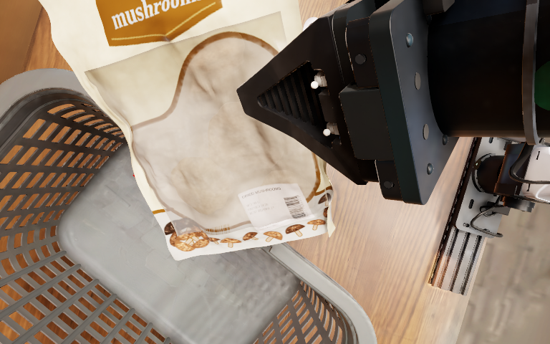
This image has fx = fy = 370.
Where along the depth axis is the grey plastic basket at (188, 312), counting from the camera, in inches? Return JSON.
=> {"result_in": 23.3}
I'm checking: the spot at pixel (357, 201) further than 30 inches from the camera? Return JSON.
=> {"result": false}
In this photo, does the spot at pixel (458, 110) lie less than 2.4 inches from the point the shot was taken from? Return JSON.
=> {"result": false}
